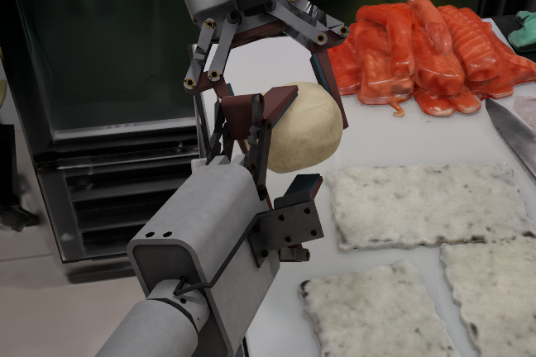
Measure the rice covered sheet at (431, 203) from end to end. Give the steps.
True size ~ 19.2 cm
Edge pixels: (333, 209), (524, 199)
Size in the image = sqrt((524 - 333)**2 + (209 - 199)**2) = 191 px
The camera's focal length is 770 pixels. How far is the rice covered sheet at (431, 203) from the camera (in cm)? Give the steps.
Distance from the camera = focal length * true size / size in the image = 770 * 19.2 / 191 = 77.4 cm
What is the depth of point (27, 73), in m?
1.468
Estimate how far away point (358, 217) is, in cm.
74.3
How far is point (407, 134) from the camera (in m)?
0.848
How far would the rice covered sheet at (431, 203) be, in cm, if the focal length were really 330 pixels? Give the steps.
Distance from the camera = focal length * true size / size in the image = 330 * 19.2 / 191 = 33.2 cm
